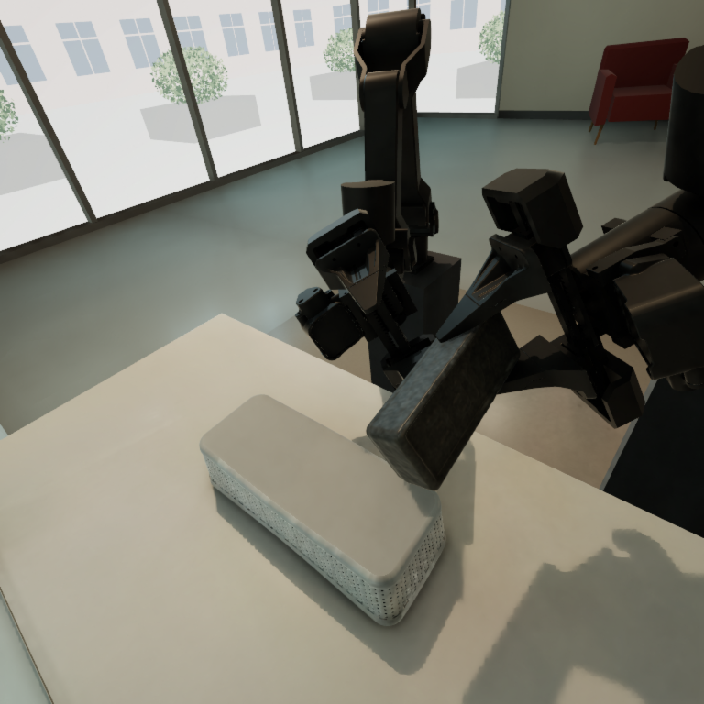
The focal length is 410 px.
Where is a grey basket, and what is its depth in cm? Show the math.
Location: (302, 471)
Endpoints: (232, 411), (428, 575)
Span in pixels = √((428 - 232)² + (575 - 411)²) = 256 px
Real span ≈ 24.0 cm
Distance from the camera = focal length × real span / span in pixels = 410 × 24.0 / 256 = 38.4 cm
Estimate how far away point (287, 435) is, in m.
0.393
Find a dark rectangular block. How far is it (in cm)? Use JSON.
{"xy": [428, 434], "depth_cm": 23.8}
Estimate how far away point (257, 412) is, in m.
0.422
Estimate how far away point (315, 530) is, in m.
0.315
